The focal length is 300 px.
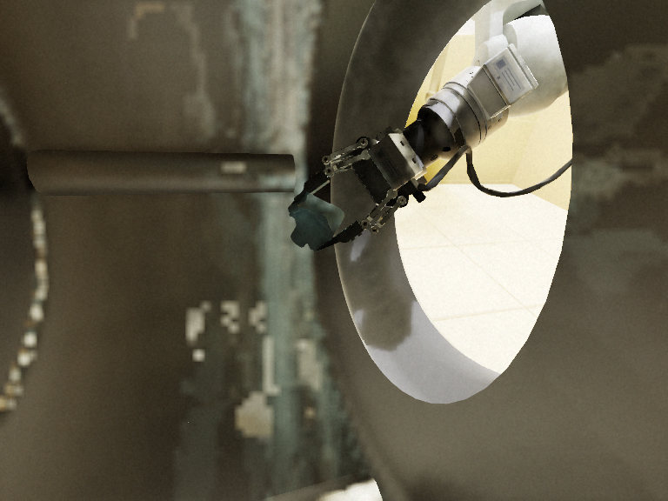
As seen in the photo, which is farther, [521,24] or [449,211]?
[449,211]

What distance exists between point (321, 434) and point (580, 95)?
1.101 ft

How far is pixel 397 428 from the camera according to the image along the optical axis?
24.8 cm

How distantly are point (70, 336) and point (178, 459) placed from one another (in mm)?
216

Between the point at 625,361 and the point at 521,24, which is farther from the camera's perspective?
the point at 521,24

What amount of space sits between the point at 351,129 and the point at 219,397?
369mm

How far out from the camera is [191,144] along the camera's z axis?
1.361 feet

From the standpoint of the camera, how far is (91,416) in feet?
1.04

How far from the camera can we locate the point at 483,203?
136.6cm

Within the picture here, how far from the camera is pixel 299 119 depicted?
434 millimetres

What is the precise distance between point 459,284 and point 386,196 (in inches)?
22.24

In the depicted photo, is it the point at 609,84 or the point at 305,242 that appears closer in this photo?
the point at 609,84

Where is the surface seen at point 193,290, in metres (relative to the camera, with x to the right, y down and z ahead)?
(-0.197, 0.057, 0.426)

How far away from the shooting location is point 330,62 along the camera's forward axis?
350mm

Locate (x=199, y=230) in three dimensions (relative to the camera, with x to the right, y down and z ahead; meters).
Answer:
(-0.196, -0.029, 0.443)

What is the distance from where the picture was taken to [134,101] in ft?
1.22

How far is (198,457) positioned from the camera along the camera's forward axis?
0.29 metres
